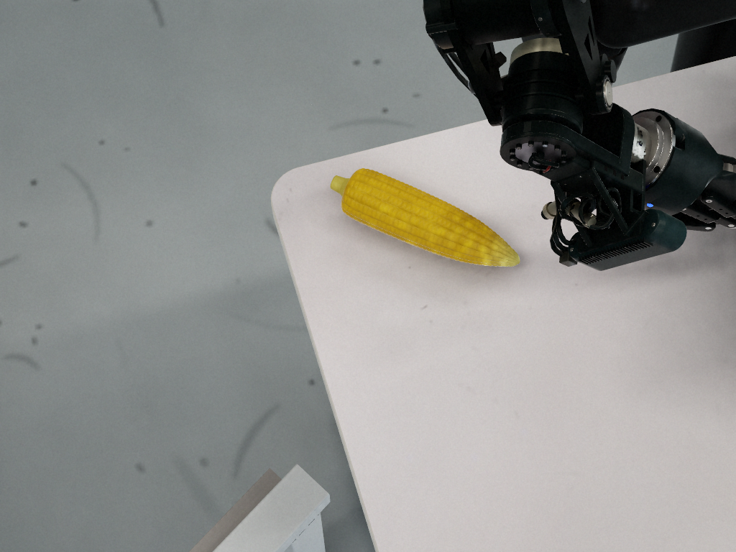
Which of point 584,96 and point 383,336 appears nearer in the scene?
point 584,96

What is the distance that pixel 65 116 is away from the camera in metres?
1.890

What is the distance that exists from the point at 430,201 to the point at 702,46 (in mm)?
572

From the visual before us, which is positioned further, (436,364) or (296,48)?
(296,48)

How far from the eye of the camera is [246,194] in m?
1.832

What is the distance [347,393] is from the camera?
911 millimetres

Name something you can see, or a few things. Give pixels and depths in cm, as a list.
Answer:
- yellow corn (433, 222): 92.7 cm

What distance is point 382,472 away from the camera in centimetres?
88.4

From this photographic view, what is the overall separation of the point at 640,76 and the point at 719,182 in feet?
4.115

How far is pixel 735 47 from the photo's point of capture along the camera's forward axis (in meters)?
1.264

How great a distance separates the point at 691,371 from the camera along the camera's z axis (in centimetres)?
92.7

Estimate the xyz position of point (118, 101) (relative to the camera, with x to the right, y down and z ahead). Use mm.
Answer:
(-480, -335, 1905)

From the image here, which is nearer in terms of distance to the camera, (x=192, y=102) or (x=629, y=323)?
(x=629, y=323)

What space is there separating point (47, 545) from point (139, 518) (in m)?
0.147

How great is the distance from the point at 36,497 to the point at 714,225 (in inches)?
47.23

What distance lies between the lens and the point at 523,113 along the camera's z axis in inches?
26.95

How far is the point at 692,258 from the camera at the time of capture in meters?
0.973

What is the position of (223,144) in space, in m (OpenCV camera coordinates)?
(-0.273, -0.248, 1.873)
